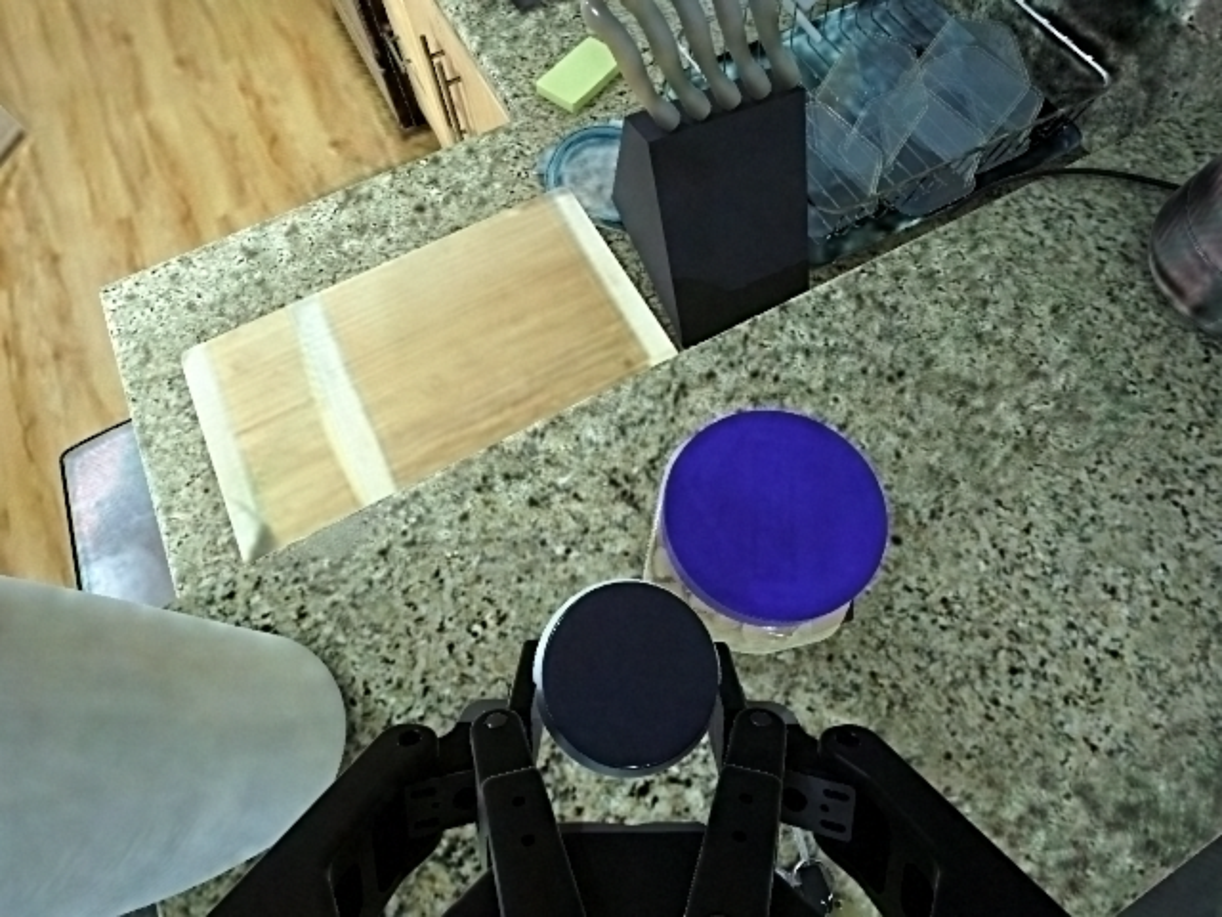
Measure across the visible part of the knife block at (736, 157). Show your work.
Real span ≈ 19.8 cm
Edge pixels: (615, 177), (805, 147)
Span in the image = √((805 − 615)² + (177 − 147)²) = 192 px
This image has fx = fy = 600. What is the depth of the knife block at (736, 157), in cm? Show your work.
Distance = focal length × real span / span in the image = 600 × 19.8 / 192 = 61.9 cm
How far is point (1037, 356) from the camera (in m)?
0.530
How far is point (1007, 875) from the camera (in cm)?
10.0
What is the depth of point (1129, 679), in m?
0.433
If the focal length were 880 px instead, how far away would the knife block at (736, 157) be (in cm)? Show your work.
Distance = focal length × real span / span in the image = 880 × 19.8 / 192 = 90.8 cm
